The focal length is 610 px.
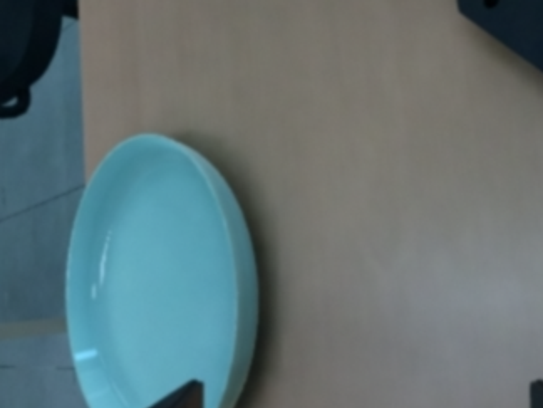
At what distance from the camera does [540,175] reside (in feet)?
0.658

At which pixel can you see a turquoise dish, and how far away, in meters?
(200, 318), 0.342 meters

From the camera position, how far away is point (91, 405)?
15.50 inches

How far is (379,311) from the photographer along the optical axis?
252 mm

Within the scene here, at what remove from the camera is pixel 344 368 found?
0.872 ft

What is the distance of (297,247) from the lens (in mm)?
291

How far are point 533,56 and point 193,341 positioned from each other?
0.780 feet

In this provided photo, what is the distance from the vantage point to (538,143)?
0.201 meters

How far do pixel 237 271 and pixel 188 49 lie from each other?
14.9 cm

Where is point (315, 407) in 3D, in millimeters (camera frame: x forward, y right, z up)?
(278, 21, -93)

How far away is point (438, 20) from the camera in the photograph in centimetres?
23.5

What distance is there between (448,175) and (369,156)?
1.61 inches

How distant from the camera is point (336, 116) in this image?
27.5cm

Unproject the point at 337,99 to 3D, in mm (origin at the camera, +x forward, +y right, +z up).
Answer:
(275, 31, 47)
